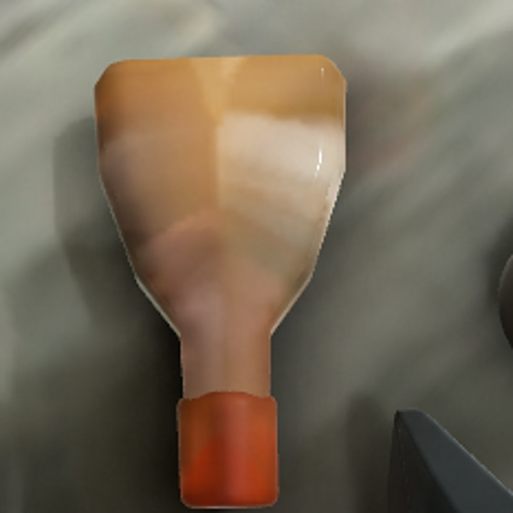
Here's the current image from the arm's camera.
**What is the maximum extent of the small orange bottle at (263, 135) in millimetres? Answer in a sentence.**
The estimate for the length of the small orange bottle at (263, 135) is 44 millimeters.

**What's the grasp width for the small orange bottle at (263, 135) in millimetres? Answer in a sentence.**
The small orange bottle at (263, 135) is roughly 27 millimeters across.

